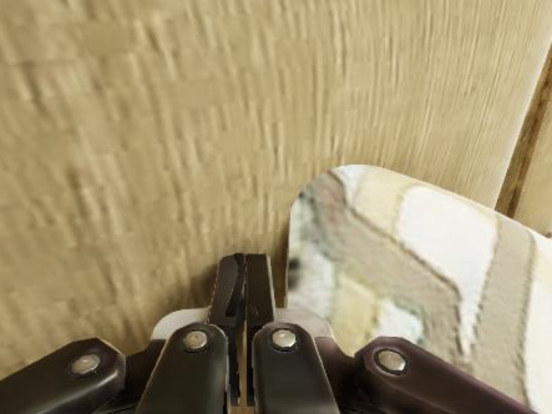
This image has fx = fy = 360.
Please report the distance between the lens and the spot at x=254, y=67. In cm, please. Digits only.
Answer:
8.7
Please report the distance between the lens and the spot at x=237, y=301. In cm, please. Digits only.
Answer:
8.4
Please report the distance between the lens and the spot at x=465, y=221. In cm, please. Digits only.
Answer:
13.9
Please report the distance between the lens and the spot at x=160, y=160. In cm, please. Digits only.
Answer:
8.2
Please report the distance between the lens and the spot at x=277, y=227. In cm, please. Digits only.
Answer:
11.4
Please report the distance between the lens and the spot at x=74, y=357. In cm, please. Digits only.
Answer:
6.1
